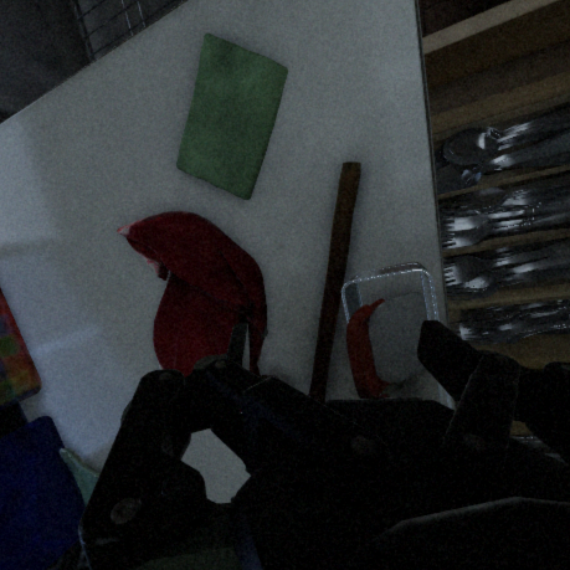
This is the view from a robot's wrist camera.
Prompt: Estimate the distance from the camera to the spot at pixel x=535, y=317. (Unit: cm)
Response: Estimated at 40 cm.

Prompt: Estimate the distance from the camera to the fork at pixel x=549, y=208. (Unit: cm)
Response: Estimated at 36 cm.

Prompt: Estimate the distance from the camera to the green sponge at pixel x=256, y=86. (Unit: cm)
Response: Estimated at 26 cm.

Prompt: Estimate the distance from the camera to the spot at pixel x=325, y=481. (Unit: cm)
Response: Estimated at 7 cm.

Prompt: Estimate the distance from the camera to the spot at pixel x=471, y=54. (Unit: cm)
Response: Estimated at 34 cm.

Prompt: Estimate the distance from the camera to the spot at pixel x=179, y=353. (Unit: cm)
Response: Estimated at 33 cm.

